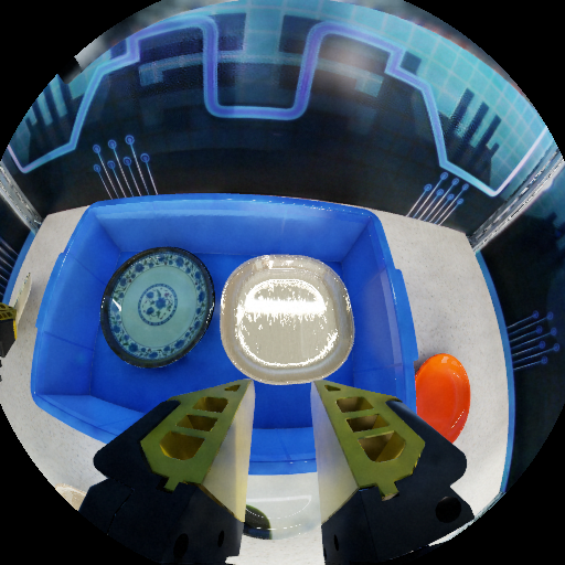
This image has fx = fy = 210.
Give me the in-plane correction for aiming the gripper at pixel (206, 235). [inches] -> Left 3.7 inches and up 2.1 inches
Give me the in-plane correction for aiming the gripper at pixel (380, 286). [inches] -> Right 3.8 inches and up 0.4 inches
Give me the in-plane correction for aiming the gripper at pixel (294, 224). [inches] -> Right 0.4 inches and up 2.5 inches
how far the teal patterned plate at pixel (158, 328) from gripper fingers
[inches] -> 7.3 inches
how far do I still have to push forward to be even with the clear plate at pixel (278, 319)
[inches] -> 5.4 inches
Give me the side offset to the clear plate at pixel (278, 319), measured from the fingertips. [inches] -> Left 0.2 inches
How far ahead of the fingertips, along the approach axis, is pixel (380, 286) (inches)? -> 4.5 inches
